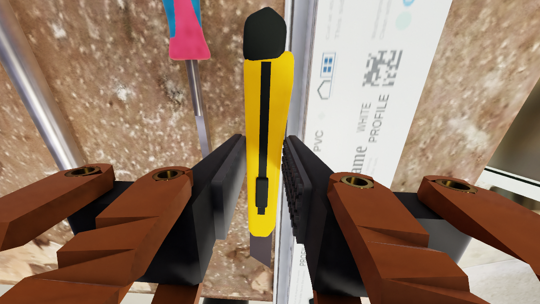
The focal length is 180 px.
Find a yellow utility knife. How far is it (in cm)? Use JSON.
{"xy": [265, 37], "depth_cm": 8.4}
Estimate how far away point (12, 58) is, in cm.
13.4
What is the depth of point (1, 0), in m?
0.12
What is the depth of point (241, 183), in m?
0.09
